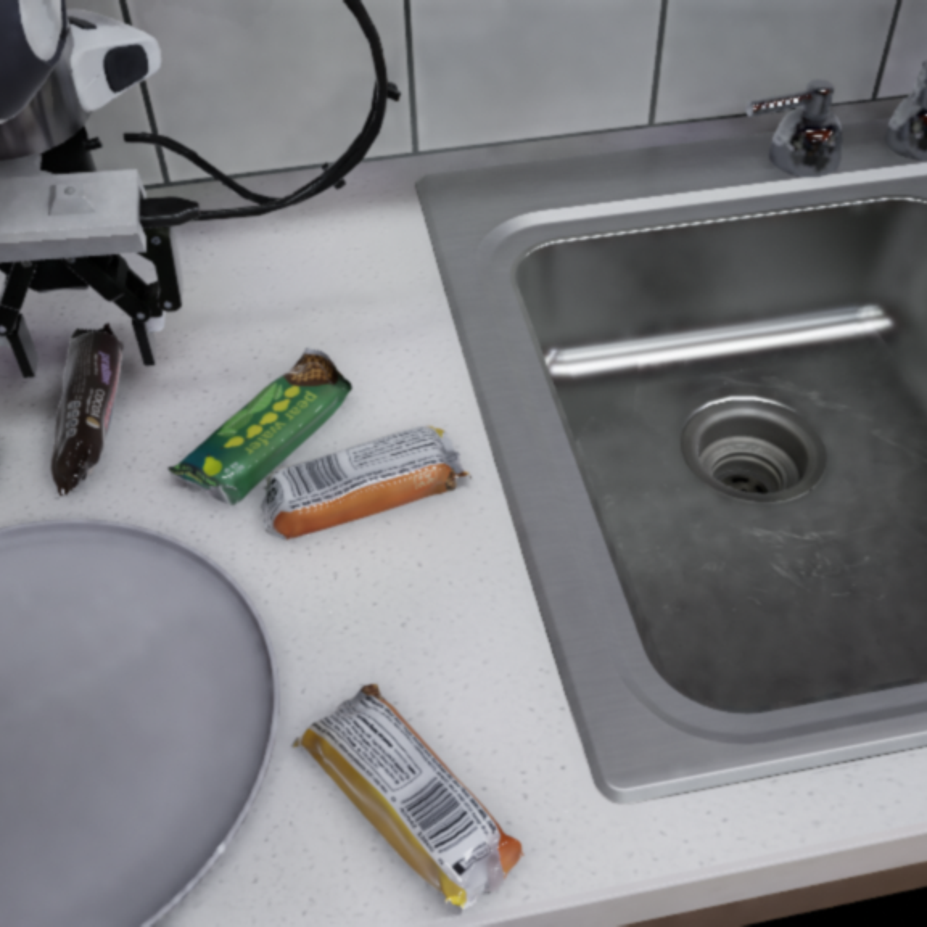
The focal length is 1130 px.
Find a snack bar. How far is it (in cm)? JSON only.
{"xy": [354, 753], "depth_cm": 53.3}
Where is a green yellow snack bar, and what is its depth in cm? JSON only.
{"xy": [240, 446], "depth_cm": 67.5}
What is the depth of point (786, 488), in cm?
89.3
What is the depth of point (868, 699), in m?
0.579
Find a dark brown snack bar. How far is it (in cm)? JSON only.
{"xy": [74, 414], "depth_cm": 68.4}
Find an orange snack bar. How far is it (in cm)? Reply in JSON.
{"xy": [287, 506], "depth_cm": 64.1}
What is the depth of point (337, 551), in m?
0.647
